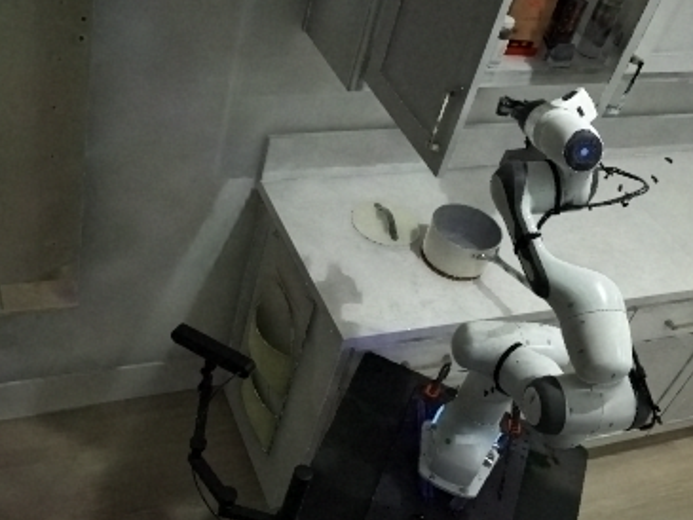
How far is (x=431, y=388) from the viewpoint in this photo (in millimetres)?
2264

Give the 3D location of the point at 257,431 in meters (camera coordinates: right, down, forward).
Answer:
(-0.290, 0.557, 2.892)

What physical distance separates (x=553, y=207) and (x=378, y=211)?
1.033 meters

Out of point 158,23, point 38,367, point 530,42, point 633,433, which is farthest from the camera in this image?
point 633,433

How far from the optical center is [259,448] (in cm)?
295.5

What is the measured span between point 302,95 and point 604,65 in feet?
2.656

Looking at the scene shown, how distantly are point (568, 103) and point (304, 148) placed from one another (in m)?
1.066

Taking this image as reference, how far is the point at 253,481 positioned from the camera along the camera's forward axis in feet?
9.779

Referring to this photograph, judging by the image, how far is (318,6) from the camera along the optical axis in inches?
89.24

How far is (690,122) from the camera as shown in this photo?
3.254 m

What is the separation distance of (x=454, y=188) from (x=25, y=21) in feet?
4.574

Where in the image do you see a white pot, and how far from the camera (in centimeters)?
[469,243], 262.4 centimeters

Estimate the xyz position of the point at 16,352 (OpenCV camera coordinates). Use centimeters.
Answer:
(-104.0, 29.0, 274.8)

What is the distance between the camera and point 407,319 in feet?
7.690

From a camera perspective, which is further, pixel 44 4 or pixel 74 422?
pixel 74 422

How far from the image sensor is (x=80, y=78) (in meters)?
2.172

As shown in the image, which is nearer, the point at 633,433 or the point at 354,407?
the point at 354,407

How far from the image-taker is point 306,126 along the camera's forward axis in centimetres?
259.4
